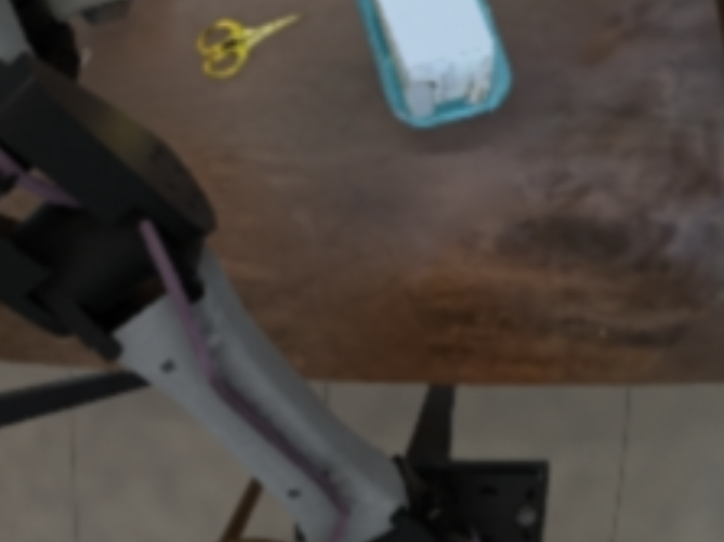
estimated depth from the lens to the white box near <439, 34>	420 millimetres
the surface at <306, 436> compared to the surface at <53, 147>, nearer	The surface at <53, 147>
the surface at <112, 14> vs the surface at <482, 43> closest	The surface at <482, 43>
